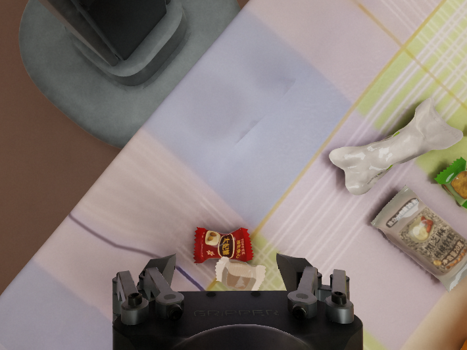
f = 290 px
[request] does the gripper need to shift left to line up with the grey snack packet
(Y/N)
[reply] N
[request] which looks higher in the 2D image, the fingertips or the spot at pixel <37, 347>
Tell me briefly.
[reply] In the 2D image, the fingertips appear higher than the spot at pixel <37, 347>.
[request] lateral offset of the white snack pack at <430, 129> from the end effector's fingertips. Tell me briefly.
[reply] Should be 178 millimeters to the right.
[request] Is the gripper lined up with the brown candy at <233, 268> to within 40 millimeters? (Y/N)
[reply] Y
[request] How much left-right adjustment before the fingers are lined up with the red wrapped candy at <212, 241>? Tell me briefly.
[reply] Maybe 10 millimeters to the left.
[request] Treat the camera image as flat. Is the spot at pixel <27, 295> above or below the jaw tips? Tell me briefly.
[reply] The spot at pixel <27, 295> appears below the jaw tips in the camera image.
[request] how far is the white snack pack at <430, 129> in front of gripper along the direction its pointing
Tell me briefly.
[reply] Close to 22 millimeters.
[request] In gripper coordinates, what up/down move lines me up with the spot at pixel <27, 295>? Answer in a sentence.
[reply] For the arm to point straight at the spot at pixel <27, 295>, its up/down shift in the end effector's frame is 44 millimeters down.
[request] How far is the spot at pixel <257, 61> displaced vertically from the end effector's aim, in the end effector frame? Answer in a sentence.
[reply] Move 162 millimeters up.
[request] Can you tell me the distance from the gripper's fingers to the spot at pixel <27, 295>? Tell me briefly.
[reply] About 178 millimeters straight-line.
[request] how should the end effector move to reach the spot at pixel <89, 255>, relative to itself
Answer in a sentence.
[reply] Travel 118 millimeters to the left, 10 millimeters down and 27 millimeters forward.
